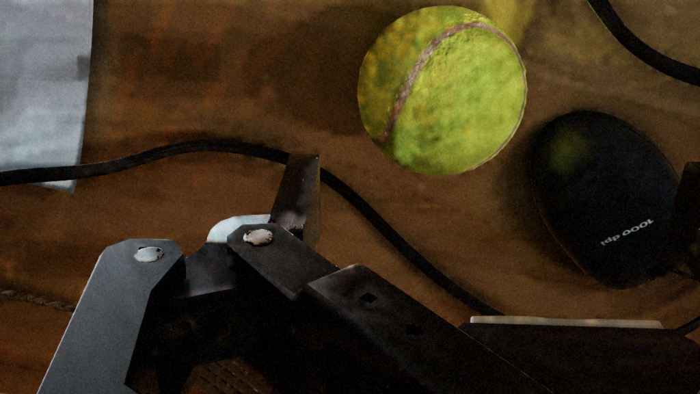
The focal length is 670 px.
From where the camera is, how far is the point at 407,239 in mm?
342

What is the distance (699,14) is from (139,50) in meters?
0.23

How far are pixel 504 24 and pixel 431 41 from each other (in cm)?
5.7

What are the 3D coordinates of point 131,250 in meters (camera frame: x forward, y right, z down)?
(0.113, -0.037, 0.009)

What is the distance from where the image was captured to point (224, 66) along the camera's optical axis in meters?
0.28

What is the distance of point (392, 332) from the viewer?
8.6 centimetres

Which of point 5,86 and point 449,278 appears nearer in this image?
point 5,86

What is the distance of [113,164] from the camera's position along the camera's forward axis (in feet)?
0.96

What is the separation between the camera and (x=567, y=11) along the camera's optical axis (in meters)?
0.26

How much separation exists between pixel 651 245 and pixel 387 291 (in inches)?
9.57

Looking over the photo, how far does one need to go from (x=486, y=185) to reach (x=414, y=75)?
0.11m

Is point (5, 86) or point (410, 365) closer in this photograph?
point (410, 365)

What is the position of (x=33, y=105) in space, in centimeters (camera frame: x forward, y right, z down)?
(28.1, -13.3, -3.8)

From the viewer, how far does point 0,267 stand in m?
0.37

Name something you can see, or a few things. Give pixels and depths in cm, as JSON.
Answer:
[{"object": "power cord", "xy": [67, 174], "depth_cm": 28.8}, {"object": "green tennis ball", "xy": [446, 62], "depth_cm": 22.0}, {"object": "black computer mouse", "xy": [616, 168], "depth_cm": 27.7}]

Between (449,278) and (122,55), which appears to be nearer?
(122,55)

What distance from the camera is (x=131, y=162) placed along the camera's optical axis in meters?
0.29

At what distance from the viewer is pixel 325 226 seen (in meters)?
0.34
